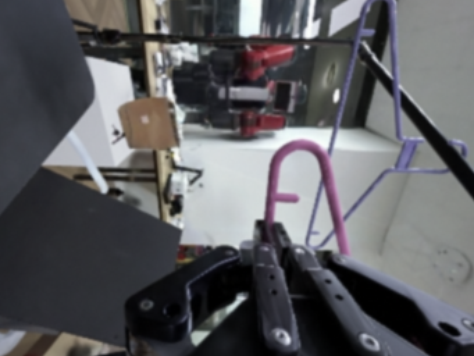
Measured only along the gripper's pointing direction, how far away from the fingertips is the black pole at (452, 160), in cm? No need to be exact. Number only.

21

how far do the fingers have to go forward to get to the purple hanger at (401, 163)
Answer in cm. No need to be exact. Number only.

22

Left or right of the gripper: the purple hanger at (401, 163)?

right

